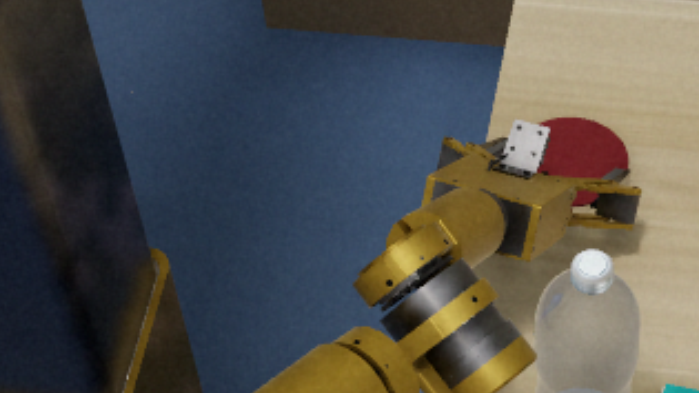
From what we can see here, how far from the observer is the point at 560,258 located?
1367 millimetres

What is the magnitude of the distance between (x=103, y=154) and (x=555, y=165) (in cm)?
38.6

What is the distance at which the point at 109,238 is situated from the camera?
4.094ft

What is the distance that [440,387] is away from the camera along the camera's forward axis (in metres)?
1.039

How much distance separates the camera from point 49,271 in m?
1.162

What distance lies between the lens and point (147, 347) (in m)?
1.332

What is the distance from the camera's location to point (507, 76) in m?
1.488

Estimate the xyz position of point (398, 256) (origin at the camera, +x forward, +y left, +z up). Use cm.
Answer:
(104.1, -2.8, -3.5)

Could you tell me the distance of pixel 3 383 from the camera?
1.282 meters

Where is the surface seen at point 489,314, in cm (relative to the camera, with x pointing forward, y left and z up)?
(104.9, -8.2, -6.9)

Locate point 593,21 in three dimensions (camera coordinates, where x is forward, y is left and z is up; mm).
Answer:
(1520, -207, 148)

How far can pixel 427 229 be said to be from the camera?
1.052 metres

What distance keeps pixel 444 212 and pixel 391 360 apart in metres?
0.141

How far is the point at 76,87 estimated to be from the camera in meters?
1.151
